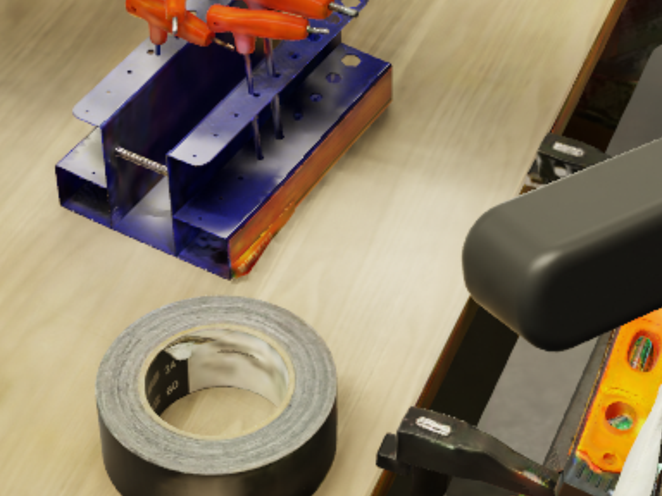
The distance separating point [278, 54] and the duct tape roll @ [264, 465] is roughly 0.29 m.
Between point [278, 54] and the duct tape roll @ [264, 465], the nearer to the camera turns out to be the duct tape roll @ [264, 465].
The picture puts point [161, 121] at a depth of 1.31 m.
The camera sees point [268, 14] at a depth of 1.23 m.
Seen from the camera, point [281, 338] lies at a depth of 1.18 m.
